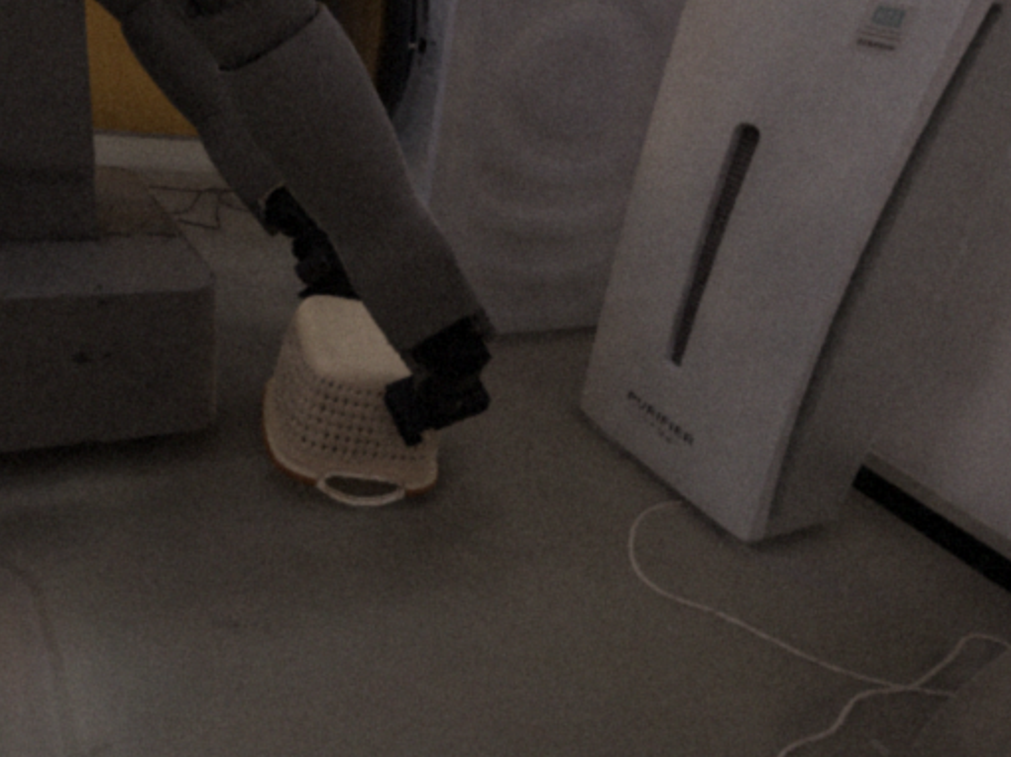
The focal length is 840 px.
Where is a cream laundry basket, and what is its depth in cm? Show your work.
Location: (367, 363)
Opposite edges: (289, 326), (390, 503)
Span in pixels = √((390 − 289)² + (503 − 326)²) = 204 px
True span ≈ 26.7 cm
Depth = focal length × true span / span in pixels = 840 × 26.7 / 204 = 109.9 cm
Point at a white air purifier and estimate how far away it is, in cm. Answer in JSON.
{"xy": [877, 143], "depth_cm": 85.2}
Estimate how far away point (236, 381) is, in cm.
127.8
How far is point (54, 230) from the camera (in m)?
1.00
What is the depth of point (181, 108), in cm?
116.2
